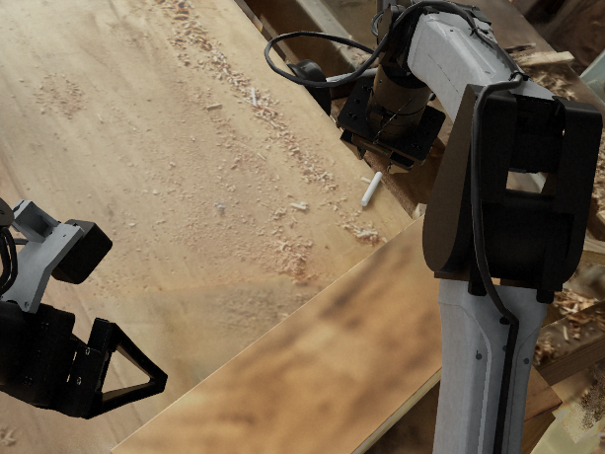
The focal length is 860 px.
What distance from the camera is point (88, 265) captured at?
61.5 cm

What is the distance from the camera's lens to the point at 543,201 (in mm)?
577

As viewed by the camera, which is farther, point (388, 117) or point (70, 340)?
point (388, 117)

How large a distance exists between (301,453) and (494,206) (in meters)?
0.291

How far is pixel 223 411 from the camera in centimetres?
73.5

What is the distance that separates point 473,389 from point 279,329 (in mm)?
282

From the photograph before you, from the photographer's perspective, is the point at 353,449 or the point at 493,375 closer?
the point at 493,375

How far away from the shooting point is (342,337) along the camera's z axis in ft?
2.687

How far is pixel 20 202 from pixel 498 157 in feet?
1.131

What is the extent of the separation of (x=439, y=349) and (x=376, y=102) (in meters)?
0.251

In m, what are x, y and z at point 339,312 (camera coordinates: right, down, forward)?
(0.036, 0.083, 0.838)

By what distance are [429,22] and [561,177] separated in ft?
0.681

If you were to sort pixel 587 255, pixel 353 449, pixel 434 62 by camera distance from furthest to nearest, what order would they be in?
pixel 587 255 → pixel 353 449 → pixel 434 62

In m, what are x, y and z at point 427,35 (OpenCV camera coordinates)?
(0.103, -0.157, 0.706)

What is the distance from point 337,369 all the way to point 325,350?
0.072ft

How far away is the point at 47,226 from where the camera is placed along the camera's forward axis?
63.6cm

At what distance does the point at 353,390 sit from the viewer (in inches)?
30.76

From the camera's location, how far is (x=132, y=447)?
69.3cm

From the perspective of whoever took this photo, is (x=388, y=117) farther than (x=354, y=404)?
Yes

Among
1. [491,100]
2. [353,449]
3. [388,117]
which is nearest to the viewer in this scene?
[491,100]

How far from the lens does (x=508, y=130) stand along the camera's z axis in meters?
0.552

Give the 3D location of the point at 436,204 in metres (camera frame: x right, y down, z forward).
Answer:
(0.092, -0.015, 0.591)

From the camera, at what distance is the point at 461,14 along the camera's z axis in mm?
689
